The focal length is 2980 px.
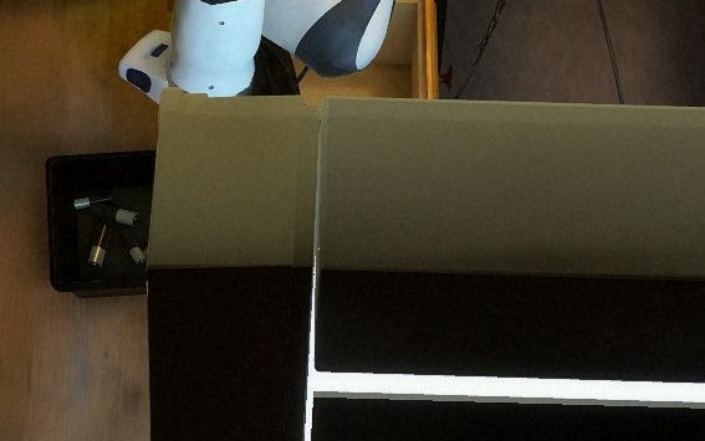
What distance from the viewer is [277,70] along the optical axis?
2.988 meters

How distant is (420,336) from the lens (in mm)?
1524

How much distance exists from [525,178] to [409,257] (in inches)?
3.12

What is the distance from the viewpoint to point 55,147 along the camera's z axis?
3224mm

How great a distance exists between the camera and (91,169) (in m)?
3.167

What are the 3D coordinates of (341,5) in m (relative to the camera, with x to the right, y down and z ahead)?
(-0.011, -0.206, 2.855)

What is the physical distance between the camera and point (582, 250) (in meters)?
1.494

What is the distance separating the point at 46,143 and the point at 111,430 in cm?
37.8

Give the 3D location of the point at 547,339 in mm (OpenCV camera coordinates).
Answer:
(100, 61, 1526)

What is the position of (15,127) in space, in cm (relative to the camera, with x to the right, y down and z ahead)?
(-36.7, -10.2, 323.8)

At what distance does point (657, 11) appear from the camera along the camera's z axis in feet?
14.488

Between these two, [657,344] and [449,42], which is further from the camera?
[449,42]

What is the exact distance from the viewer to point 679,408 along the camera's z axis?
1.550 meters

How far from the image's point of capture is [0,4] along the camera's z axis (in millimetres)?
3342

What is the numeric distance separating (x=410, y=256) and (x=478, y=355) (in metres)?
0.081

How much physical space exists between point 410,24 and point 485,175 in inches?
76.90

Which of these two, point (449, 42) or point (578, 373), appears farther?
point (449, 42)

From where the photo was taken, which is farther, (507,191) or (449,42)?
(449,42)

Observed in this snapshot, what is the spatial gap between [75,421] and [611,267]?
1590 mm

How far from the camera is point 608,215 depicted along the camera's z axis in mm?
1508

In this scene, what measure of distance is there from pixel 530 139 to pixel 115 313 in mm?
1602
